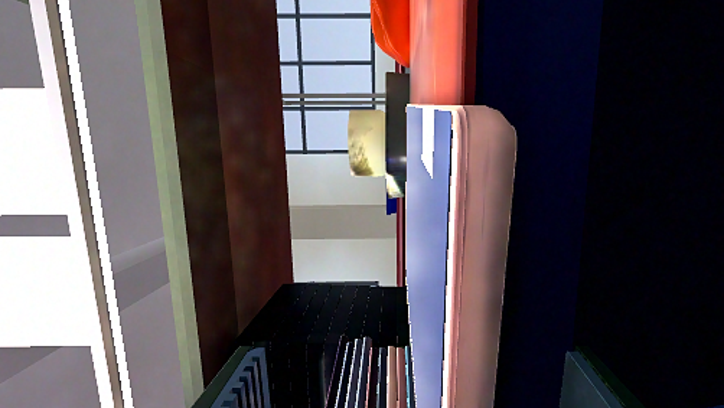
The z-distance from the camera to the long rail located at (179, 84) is twenty-four inches.
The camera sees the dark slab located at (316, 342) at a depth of twenty-five inches.
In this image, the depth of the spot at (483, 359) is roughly three inches.
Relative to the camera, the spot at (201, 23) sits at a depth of twenty-eight inches.
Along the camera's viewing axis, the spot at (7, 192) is twenty-seven inches out.
